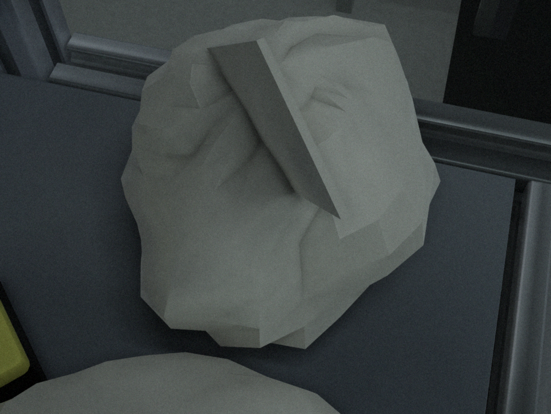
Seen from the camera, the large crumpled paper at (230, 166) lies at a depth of 20.8 centimeters.
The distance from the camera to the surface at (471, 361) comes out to 25.2 centimeters.
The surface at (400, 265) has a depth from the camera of 27.1 centimeters.
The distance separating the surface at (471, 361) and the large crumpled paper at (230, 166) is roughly 11.0 centimeters.
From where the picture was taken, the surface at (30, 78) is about 32.1 centimeters away.
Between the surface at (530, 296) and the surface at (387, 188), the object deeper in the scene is the surface at (530, 296).
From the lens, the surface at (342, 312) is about 23.1 centimeters away.
